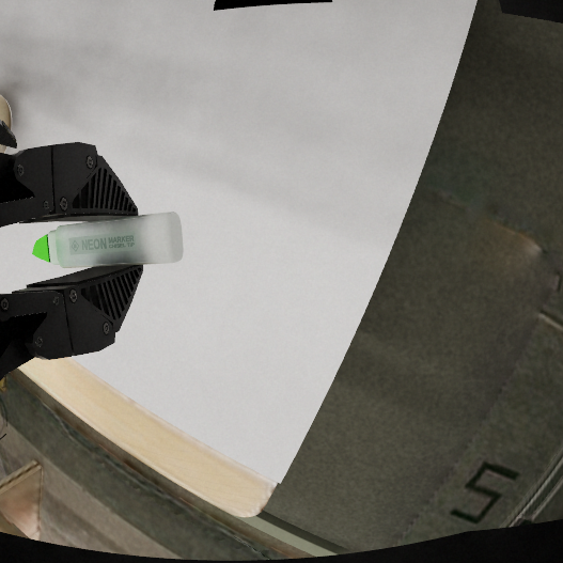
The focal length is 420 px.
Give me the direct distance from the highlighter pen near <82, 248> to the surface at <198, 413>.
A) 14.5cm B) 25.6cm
B
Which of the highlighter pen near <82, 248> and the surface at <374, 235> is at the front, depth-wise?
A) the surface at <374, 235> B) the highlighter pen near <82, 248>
B
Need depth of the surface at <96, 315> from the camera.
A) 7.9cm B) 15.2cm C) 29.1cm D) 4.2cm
B
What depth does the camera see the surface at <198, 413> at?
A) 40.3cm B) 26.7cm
A
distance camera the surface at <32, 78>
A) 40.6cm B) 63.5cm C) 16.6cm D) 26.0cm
A
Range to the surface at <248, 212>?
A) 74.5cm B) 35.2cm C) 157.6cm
B
